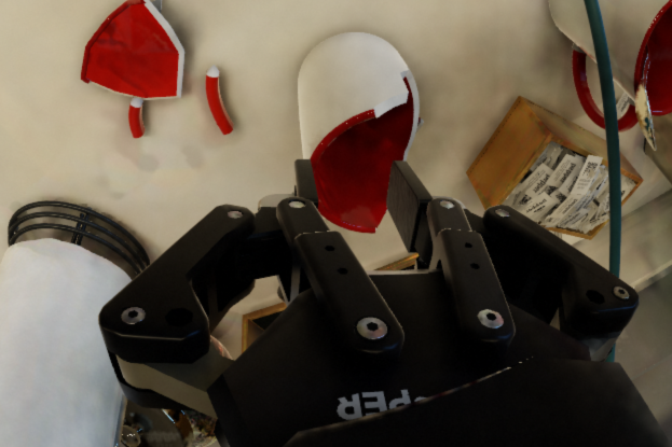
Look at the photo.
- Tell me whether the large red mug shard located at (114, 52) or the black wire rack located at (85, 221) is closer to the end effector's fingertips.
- The large red mug shard, it's closer.
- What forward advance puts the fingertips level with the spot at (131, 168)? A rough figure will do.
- Approximately 16 cm.
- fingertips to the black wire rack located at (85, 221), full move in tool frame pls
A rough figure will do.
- The gripper should go 21 cm to the left, 12 cm down and 16 cm forward.
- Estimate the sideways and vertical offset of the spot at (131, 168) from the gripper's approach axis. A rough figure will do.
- The alignment correction needed for the spot at (131, 168) in the gripper's own frame is 16 cm to the left and 6 cm down.
